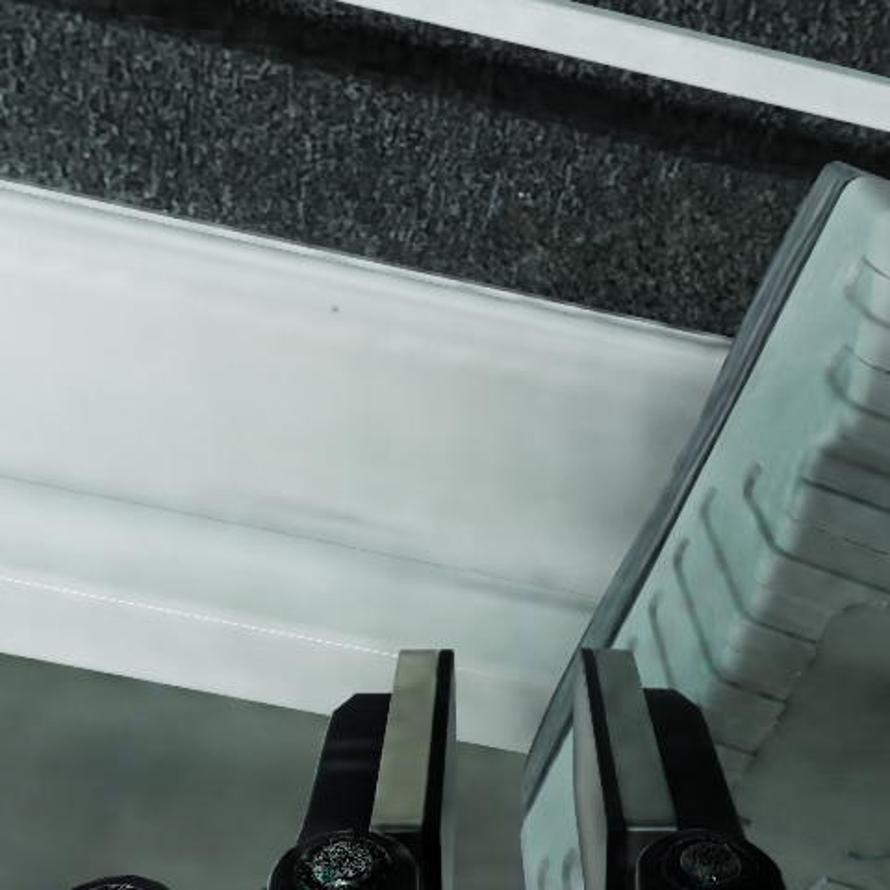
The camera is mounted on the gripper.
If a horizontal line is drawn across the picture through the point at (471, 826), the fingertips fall above it.
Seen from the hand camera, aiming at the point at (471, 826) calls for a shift down.
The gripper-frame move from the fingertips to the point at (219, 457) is 58 mm left, 2 mm up and 100 mm forward.
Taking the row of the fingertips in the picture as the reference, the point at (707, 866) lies below it.
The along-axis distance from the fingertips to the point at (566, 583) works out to 106 mm.
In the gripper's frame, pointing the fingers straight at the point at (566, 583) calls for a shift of 14 mm right and 29 mm down.
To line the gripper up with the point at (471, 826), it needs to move 11 mm left.
